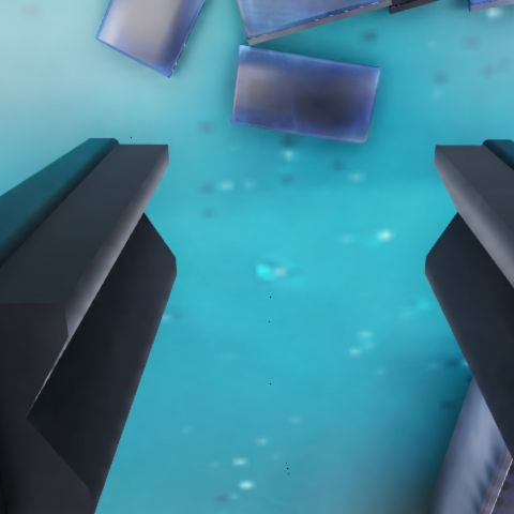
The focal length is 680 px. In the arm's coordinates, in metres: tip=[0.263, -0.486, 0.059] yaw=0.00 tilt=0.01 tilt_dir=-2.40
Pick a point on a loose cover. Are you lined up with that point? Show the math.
Loose cover: pixel (322, 97)
Spot straight below the gripper: (298, 153)
Gap right in the image ≈ 0.004 m
Gap up in the image ≈ 0.012 m
Image right, in the arm's axes = (cos(yaw), sin(yaw)) = (cos(0.00), sin(0.00)) = (1.000, 0.000)
Image up, in the arm's axes = (-sin(yaw), cos(yaw)) = (0.000, 1.000)
Move = gap right × image right + gap up × image up = 0.004 × (1.000, 0.000) + 0.012 × (0.000, 1.000) = (0.004, 0.012) m
New position = tip + move = (0.263, -0.486) + (0.004, 0.012) = (0.267, -0.474) m
Distance to move = √(0.004² + 0.012²) = 0.013 m
Lined up (within 0.02 m)? 0.013 < 0.02, so yes
